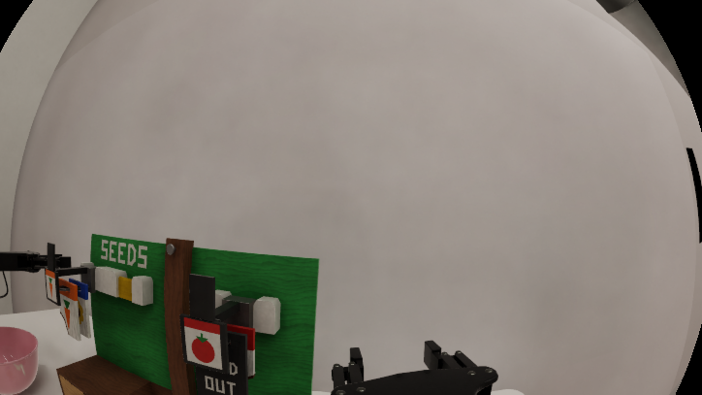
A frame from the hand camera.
Tool tip moves 35 millimeters along its heading. Still short of pixel (205, 254) afterwards?
Answer:
Yes.
In the gripper's frame of reference, is the carrot seed packet near (69, 302) up or down from the jaws' axis, and how much?
Answer:
Up: 7 millimeters.
How far is pixel (437, 130) beyond where the jaws currently end, along the gripper axis?
Answer:
Around 231 millimeters.
